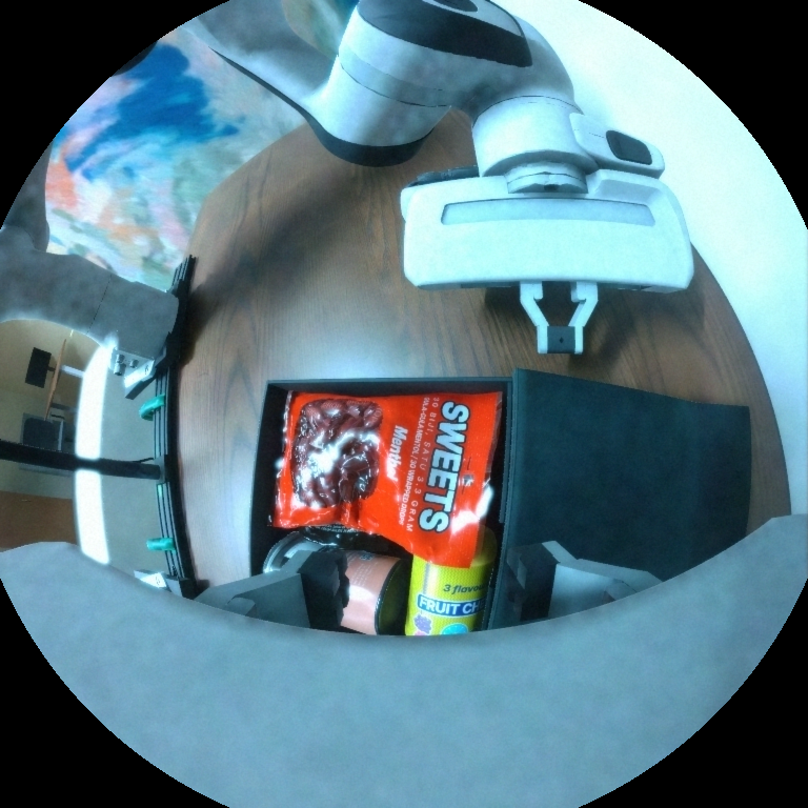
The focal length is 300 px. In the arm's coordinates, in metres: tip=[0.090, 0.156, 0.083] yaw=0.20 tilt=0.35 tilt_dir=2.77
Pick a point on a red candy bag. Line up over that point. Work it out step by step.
Red candy bag: pixel (392, 446)
Where the gripper would land: (467, 524)
Gap right in the image ≈ -0.039 m
Gap up in the image ≈ 0.047 m
Image right, in the arm's axes = (cos(yaw), sin(yaw)) = (cos(0.20), sin(0.20)) = (0.980, 0.199)
Image up, in the arm's axes = (-sin(yaw), cos(yaw)) = (-0.199, 0.980)
Move = gap right × image right + gap up × image up = -0.039 × (0.980, 0.199) + 0.047 × (-0.199, 0.980) = (-0.048, 0.038) m
Target = tip + move = (0.090, 0.156) + (-0.048, 0.038) = (0.042, 0.194) m
Distance to move = √((-0.048)² + 0.038²) = 0.061 m
Lined up before moving (within 0.02 m)? 0.061 ≥ 0.02, so no
